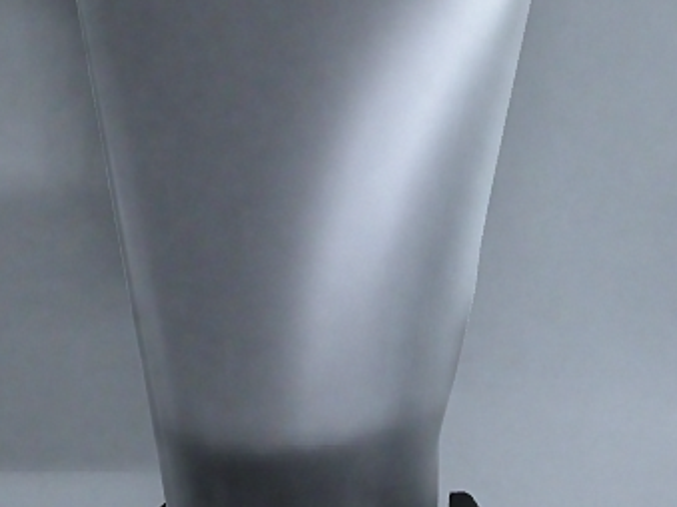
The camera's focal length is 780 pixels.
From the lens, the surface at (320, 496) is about 9 centimeters away.
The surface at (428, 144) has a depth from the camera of 8 centimeters.
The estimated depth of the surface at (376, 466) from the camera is 9 centimeters.
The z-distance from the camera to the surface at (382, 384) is 8 centimeters.
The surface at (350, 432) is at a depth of 8 centimeters.
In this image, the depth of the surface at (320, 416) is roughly 8 centimeters.
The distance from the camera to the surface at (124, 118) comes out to 8 centimeters.
